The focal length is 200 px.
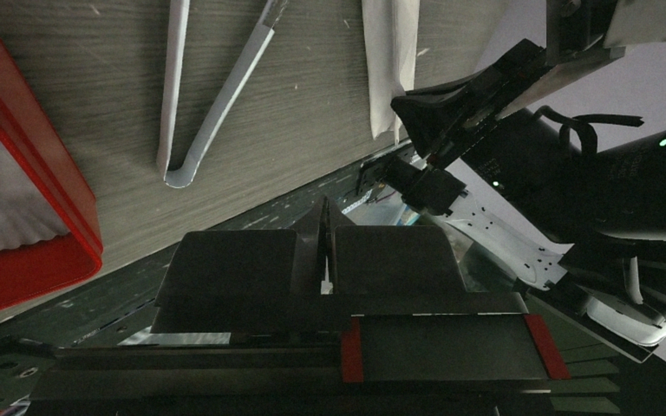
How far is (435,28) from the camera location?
11.18 inches

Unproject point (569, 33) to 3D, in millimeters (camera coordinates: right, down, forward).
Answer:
(107, -79, 90)

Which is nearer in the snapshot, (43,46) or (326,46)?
(43,46)

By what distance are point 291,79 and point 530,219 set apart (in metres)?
0.245

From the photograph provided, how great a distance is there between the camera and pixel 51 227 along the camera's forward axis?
0.123m

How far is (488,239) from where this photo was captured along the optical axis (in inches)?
13.14

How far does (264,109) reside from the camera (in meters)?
0.187

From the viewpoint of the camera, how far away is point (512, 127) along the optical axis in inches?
5.90

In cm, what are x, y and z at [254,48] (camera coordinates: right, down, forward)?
(-5.3, -10.8, 13.5)

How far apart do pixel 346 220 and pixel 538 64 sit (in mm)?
173

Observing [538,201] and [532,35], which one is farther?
[532,35]

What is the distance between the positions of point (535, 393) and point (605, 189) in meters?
0.145

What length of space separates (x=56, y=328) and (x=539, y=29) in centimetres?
84.9

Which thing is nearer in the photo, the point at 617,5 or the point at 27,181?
the point at 617,5

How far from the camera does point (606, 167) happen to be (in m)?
0.109

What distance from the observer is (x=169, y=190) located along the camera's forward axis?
0.564 ft

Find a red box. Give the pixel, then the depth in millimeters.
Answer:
[29,126], 82 millimeters

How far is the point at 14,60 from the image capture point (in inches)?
3.65
